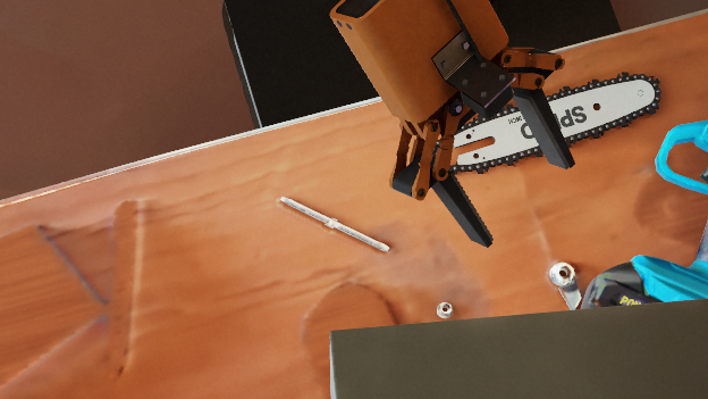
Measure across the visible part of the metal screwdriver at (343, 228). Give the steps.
Actual size ≈ 9.6 cm
Edges: (281, 197), (388, 251)
Apparent size = √((388 − 281)² + (251 − 197)²) = 120 px
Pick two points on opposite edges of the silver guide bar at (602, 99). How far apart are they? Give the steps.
Actual size ≈ 3.1 cm
Edges: (598, 87), (609, 122)
Apparent size = √((609 − 598)² + (122 − 87)²) = 37 px
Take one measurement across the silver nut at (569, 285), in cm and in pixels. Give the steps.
Actual size ≈ 3.5 cm
Edges: (555, 263), (579, 301)
Apparent size = √((579 − 555)² + (301 − 263)²) = 45 px
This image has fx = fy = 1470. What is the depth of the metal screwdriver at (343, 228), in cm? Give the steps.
Distance = focal length × actual size ÷ apparent size = 1470 × 9.6 ÷ 120 = 117.6 cm
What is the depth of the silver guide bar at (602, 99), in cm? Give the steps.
Distance = focal length × actual size ÷ apparent size = 1470 × 3.1 ÷ 37 = 123.2 cm
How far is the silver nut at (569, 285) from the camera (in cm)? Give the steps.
Distance = focal length × actual size ÷ apparent size = 1470 × 3.5 ÷ 45 = 114.3 cm
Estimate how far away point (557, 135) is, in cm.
98.0
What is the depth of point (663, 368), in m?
0.681
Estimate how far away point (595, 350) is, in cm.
68.4
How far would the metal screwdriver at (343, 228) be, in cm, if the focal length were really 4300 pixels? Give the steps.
Distance = focal length × actual size ÷ apparent size = 4300 × 9.6 ÷ 120 = 344.0 cm
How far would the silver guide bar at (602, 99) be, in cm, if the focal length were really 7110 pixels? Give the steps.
Distance = focal length × actual size ÷ apparent size = 7110 × 3.1 ÷ 37 = 595.7 cm
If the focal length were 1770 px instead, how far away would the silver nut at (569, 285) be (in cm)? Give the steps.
Distance = focal length × actual size ÷ apparent size = 1770 × 3.5 ÷ 45 = 137.7 cm
